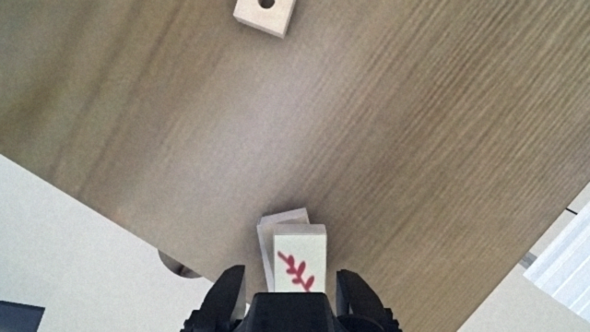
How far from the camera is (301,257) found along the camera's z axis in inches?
7.29

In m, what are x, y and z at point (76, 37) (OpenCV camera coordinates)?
(-0.135, -0.080, 0.205)

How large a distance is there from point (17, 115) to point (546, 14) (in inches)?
13.30

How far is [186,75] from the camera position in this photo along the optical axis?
0.685 feet

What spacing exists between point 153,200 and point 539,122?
0.261m

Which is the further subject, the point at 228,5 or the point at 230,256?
the point at 230,256

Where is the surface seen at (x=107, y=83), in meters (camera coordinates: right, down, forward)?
(-0.119, -0.053, 0.210)

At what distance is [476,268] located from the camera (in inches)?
9.27

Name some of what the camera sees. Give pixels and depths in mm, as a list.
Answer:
- white block (294,273): 187 mm
- light square block (262,20): 187 mm

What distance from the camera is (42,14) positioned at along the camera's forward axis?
202 millimetres

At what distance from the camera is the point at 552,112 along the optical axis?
21.2 cm

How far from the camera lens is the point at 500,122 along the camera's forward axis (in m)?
0.214

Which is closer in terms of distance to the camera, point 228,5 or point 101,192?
point 228,5

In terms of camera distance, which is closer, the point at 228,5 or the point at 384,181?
the point at 228,5

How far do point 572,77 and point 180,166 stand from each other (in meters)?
0.258

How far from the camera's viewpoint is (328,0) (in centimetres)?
19.9

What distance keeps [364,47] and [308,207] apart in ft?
0.361

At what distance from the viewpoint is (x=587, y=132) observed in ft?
0.705
